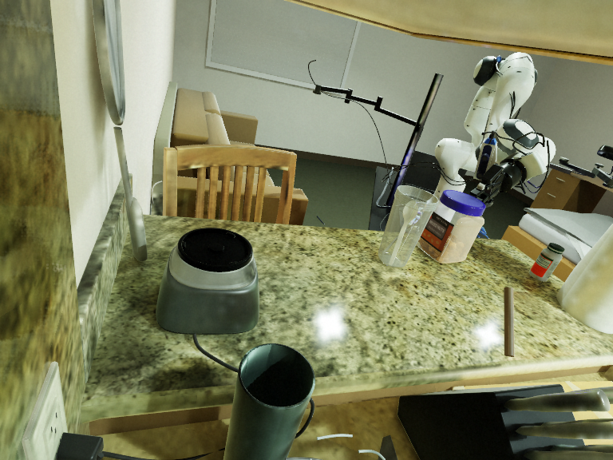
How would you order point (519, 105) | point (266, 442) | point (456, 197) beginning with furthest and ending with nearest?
point (519, 105) > point (456, 197) > point (266, 442)

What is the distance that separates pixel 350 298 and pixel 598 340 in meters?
0.59

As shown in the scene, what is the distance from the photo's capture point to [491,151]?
3.435 ft

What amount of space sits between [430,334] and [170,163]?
85.6 cm

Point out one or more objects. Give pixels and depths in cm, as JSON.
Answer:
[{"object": "dark open cylinder", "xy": [274, 388], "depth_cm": 48.5}, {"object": "round appliance", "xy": [223, 281], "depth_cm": 54.2}, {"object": "bottle", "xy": [542, 272], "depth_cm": 100.8}, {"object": "wooden chair", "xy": [269, 158], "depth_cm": 129.0}, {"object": "clear container", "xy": [404, 235], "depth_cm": 83.7}]

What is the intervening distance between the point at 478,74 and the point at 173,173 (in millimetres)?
1144

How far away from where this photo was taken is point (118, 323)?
0.55m

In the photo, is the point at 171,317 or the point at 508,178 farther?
the point at 508,178

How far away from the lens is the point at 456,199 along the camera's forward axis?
3.037ft

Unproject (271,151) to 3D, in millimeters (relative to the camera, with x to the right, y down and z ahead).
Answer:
(-125, -283, 1284)

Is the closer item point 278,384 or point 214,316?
point 278,384

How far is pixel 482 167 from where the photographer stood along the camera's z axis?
43.05 inches

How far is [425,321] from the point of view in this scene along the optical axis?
2.398ft

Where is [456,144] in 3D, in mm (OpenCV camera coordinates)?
(624, -356, 1479)

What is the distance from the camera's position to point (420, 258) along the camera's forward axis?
3.184 feet

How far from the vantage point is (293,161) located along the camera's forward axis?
133.1 centimetres

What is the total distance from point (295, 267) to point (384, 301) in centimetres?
20.5

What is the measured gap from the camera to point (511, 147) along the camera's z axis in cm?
107.0
